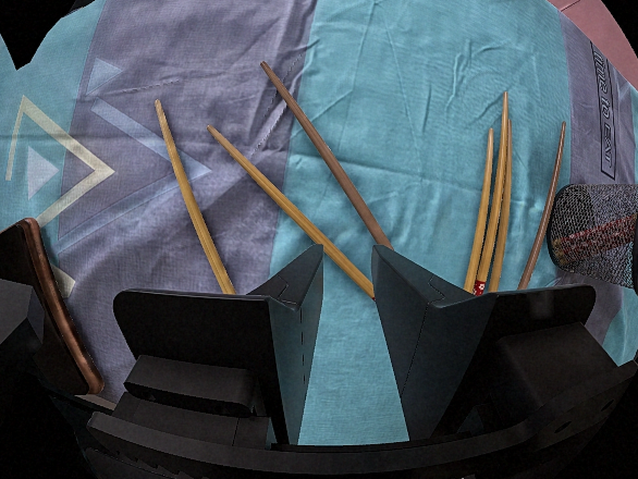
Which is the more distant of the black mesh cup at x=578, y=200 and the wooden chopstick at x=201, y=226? The black mesh cup.
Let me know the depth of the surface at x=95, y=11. 0.141 meters.
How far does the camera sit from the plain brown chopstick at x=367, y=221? 0.183 meters.
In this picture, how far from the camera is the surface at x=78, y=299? 0.175 meters.
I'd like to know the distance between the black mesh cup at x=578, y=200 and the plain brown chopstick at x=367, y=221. 0.228 meters.
